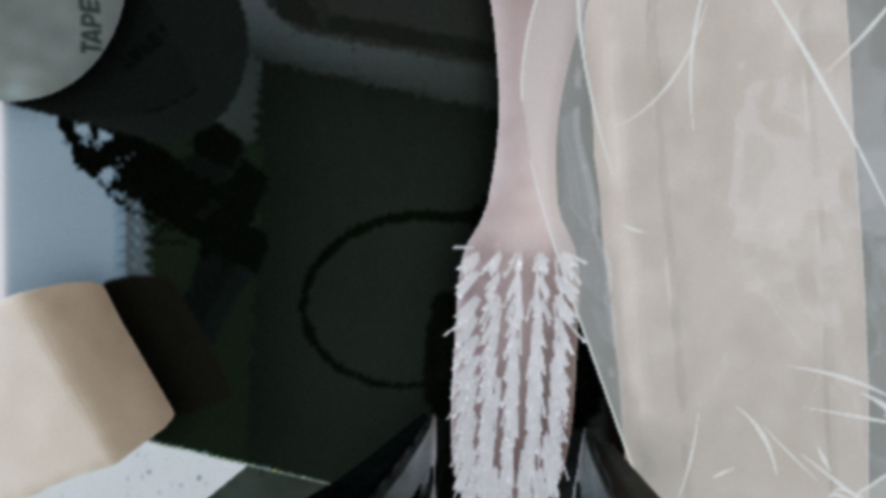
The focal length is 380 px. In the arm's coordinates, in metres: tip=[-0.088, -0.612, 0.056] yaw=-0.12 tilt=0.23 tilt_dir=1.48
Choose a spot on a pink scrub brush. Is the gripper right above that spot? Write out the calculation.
Pink scrub brush: at (500, 412)
Where the gripper would land: (505, 430)
Gap right in the picture ≈ -0.001 m
Gap up in the picture ≈ 0.002 m
Picture right, in the arm's axes = (cos(yaw), sin(yaw)) = (cos(-0.12), sin(-0.12)) = (0.993, -0.120)
Picture up, in the arm's axes = (-sin(yaw), cos(yaw)) = (0.120, 0.993)
Move = gap right · picture right + gap up · picture up = -0.001 · (0.993, -0.120) + 0.002 · (0.120, 0.993) = (-0.001, 0.002) m
Goal = tip + move = (-0.088, -0.612) + (-0.001, 0.002) = (-0.089, -0.610) m
Length of the move = √((-0.001)² + 0.002²) = 0.002 m
Lined up (within 0.02 m)? 0.002 < 0.02, so yes
